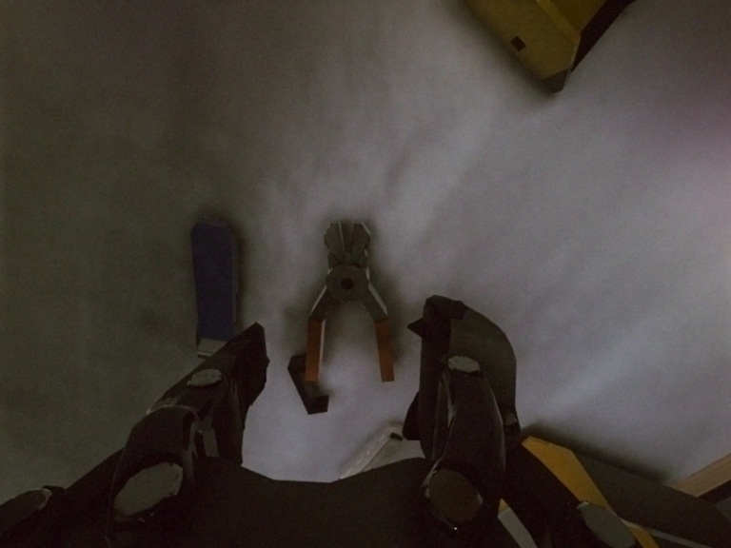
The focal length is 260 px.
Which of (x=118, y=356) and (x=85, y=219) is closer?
(x=85, y=219)

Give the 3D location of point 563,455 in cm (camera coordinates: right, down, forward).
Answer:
(11.6, 10.6, 15.2)

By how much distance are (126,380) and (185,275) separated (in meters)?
0.092

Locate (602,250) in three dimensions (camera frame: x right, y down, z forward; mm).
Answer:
(114, -11, 125)

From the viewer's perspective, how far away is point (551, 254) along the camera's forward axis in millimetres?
126

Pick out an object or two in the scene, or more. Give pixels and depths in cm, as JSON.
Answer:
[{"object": "nippers", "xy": [345, 287], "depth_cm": 11.7}]

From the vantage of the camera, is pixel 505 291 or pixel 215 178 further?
pixel 505 291

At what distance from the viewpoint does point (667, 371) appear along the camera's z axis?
0.514ft

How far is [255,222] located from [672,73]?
174mm

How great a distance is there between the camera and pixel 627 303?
137 millimetres

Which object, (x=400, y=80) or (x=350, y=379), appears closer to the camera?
(x=400, y=80)

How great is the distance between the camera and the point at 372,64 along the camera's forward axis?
0.311 feet

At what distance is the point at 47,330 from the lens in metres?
0.145

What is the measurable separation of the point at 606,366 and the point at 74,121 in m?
0.290

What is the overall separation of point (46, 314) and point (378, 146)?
0.197m

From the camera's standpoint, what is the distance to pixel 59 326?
0.144m

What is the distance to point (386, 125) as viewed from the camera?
4.05 inches

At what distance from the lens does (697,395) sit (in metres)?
0.165
